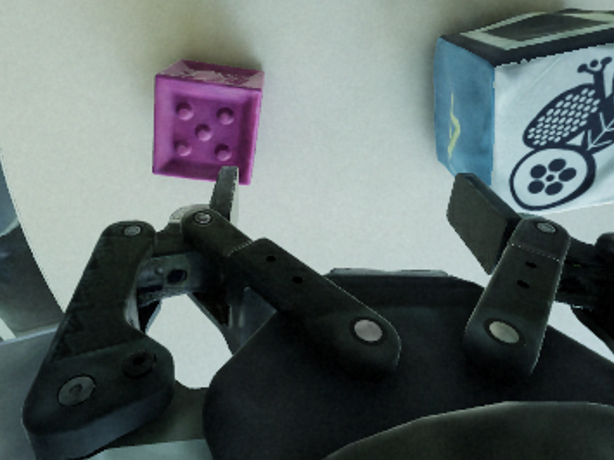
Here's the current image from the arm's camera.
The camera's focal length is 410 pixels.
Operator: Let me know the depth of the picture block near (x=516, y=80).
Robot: roughly 170 mm
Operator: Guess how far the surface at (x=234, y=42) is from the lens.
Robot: roughly 225 mm
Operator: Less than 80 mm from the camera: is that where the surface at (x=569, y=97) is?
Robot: no
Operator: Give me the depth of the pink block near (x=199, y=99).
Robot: roughly 195 mm
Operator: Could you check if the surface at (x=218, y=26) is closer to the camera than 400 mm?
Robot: yes
